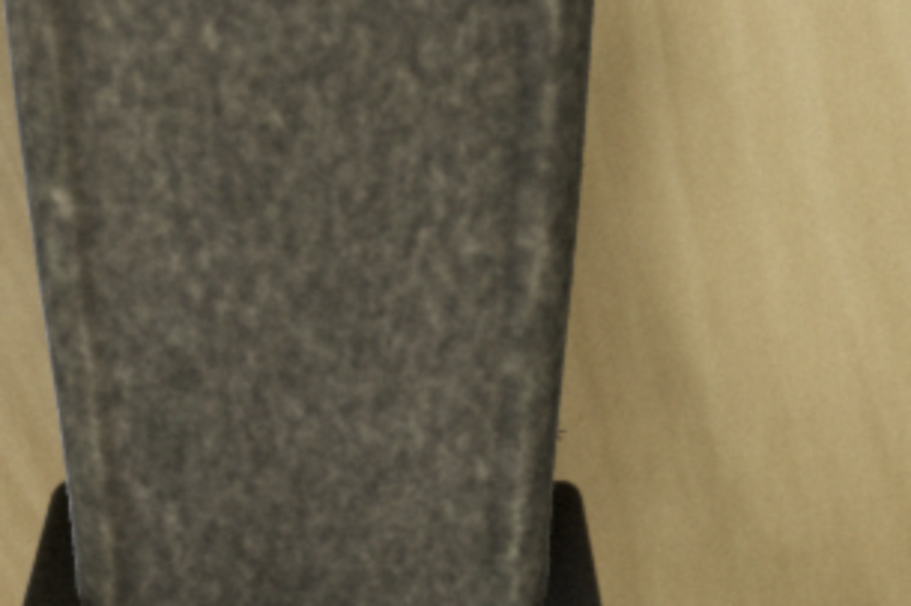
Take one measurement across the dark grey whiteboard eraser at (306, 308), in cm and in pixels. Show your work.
Real size ≈ 4.7 cm
Endpoints: (42, 308), (569, 308)
Size in the image = 569 − 42 = 527 px
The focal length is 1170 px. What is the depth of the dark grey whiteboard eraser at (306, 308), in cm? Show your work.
Depth = focal length × real size ÷ size in the image = 1170 × 4.7 ÷ 527 = 10.4 cm
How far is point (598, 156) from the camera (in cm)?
18.4
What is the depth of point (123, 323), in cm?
10.6
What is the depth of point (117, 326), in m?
0.106
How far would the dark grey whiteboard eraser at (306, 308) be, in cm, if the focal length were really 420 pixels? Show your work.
Depth = focal length × real size ÷ size in the image = 420 × 4.7 ÷ 527 = 3.7 cm
